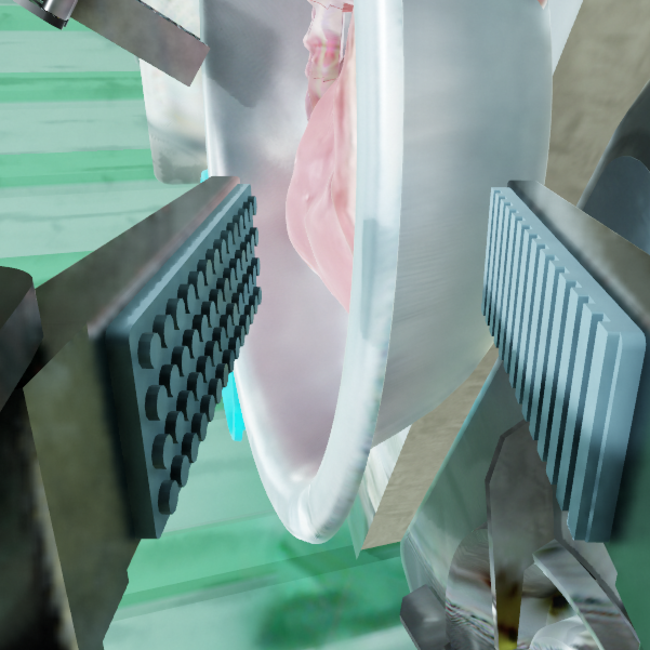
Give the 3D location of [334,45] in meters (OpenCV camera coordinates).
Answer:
(0.005, -0.132, 0.311)

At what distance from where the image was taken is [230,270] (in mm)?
90

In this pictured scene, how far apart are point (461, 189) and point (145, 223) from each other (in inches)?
3.46

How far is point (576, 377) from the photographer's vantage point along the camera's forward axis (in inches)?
2.42

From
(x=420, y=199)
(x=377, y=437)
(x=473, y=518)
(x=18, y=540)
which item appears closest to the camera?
(x=18, y=540)

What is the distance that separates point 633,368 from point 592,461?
10 millimetres

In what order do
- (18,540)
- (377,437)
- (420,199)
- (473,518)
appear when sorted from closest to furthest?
1. (18,540)
2. (420,199)
3. (377,437)
4. (473,518)

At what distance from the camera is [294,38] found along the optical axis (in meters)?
0.367

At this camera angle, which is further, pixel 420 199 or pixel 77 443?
pixel 420 199

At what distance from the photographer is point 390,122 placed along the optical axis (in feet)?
0.372

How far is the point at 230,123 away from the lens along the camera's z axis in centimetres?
39.2

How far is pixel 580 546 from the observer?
0.641 feet

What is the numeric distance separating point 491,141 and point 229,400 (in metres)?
0.440

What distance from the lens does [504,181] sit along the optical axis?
0.158 meters

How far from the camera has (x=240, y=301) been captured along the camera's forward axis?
0.319 feet

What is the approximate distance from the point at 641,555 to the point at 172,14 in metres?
0.478

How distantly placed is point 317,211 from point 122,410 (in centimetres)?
21.7

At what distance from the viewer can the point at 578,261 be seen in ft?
0.232

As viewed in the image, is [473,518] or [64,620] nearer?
[64,620]

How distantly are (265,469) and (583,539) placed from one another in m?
0.238

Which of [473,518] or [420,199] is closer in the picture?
[420,199]

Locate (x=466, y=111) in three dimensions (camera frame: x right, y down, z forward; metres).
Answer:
(0.032, -0.047, 0.144)

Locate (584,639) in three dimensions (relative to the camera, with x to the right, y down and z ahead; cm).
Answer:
(8.6, 10.4, 21.6)
